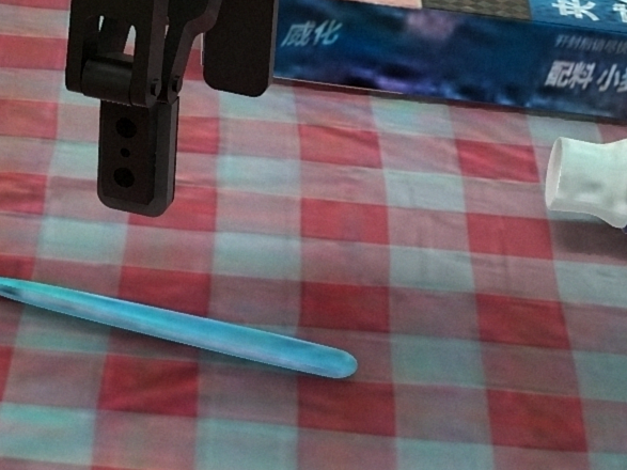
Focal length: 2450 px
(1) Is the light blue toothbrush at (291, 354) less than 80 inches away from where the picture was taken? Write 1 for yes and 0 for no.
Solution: 1
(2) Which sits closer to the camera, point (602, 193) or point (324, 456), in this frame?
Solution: point (324, 456)
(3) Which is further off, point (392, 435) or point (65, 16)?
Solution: point (65, 16)
